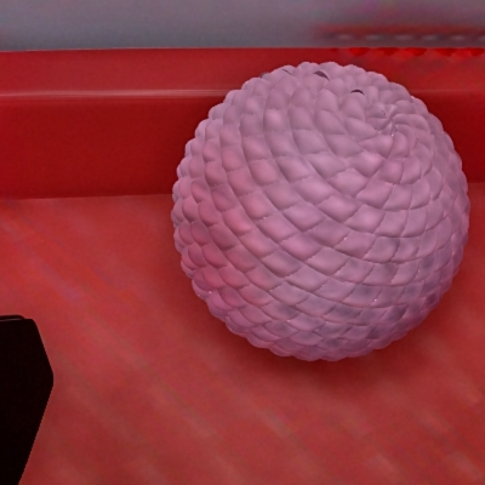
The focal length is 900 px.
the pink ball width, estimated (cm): 3.8
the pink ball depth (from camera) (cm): 10.5
